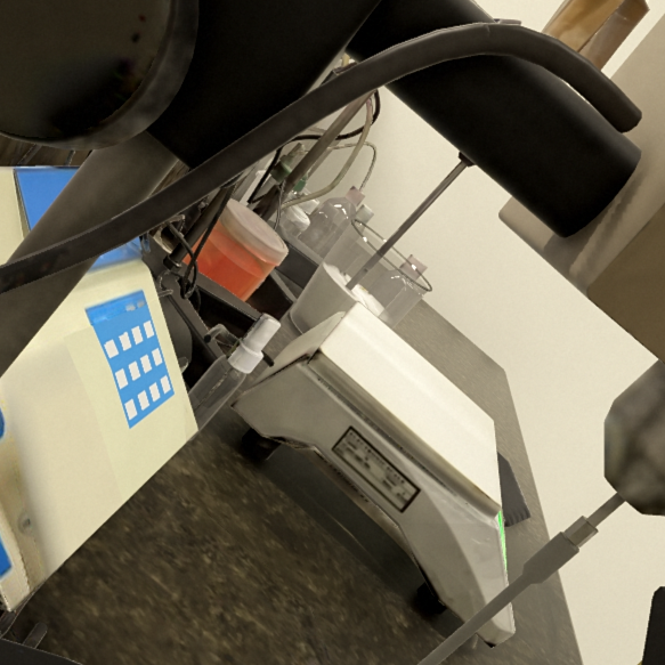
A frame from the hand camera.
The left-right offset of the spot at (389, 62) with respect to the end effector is 23mm right.
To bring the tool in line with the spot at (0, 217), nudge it left.
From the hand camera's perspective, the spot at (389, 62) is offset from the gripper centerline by 51mm up.
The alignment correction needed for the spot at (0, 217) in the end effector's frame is 117mm left and 26mm down.
